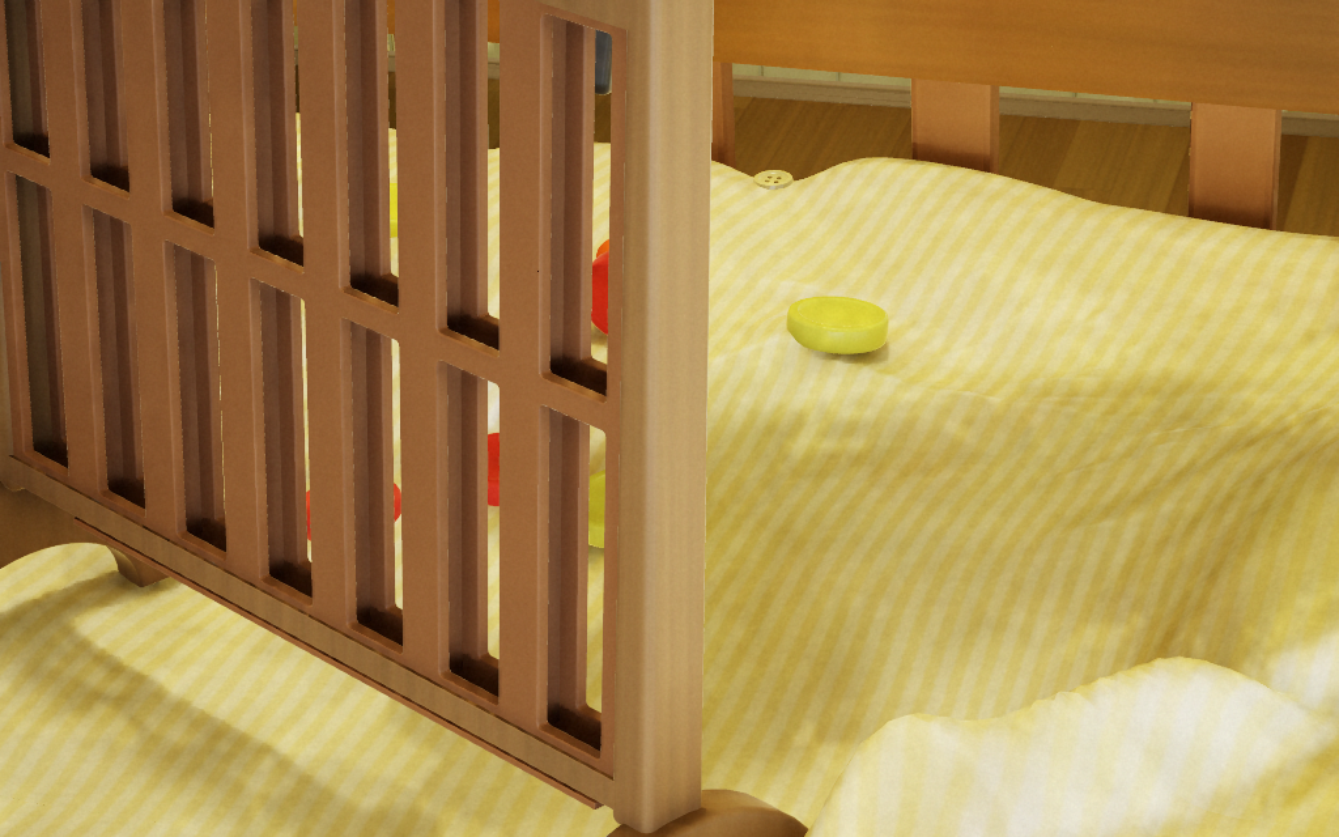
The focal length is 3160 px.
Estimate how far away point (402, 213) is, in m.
0.726
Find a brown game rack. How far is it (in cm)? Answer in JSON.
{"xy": [86, 203], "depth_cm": 81.9}
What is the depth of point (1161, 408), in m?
0.945
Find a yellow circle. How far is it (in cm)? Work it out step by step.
Pixel: (867, 332)
Endpoints: (787, 320), (887, 329)
Span in pixels = √((887 - 787)² + (329 - 320)²) = 100 px
True span ≈ 3.2 cm
Distance from the camera = focal length × true span / span in pixels = 3160 × 3.2 / 100 = 101.1 cm
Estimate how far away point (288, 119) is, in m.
0.770
